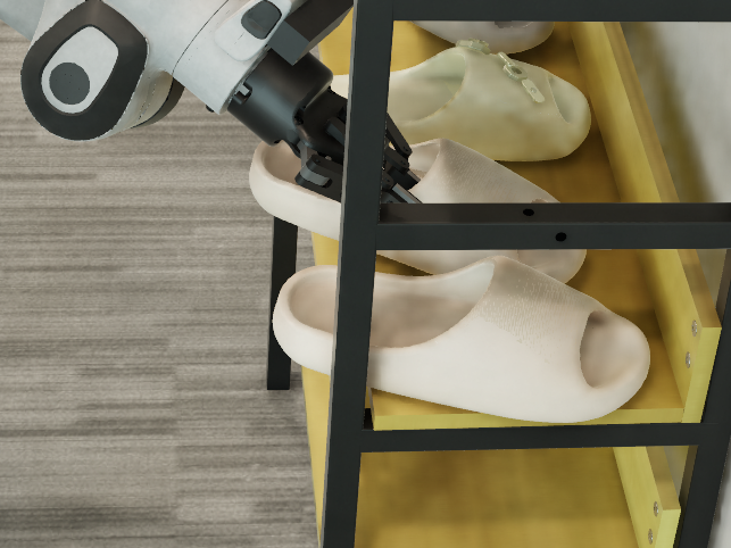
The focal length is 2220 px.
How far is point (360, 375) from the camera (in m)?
1.586
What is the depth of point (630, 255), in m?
1.779
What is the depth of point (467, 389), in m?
1.606
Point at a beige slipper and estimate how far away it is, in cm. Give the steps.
Position in the image: (425, 342)
Endpoints: (493, 414), (523, 263)
Size in pixels = sqrt((523 - 493)^2 + (414 - 263)^2) = 154 px
Physical size ≈ 11.4 cm
Depth = focal length * physical size / size in pixels = 2220 * 11.4 / 154 = 164.3 cm
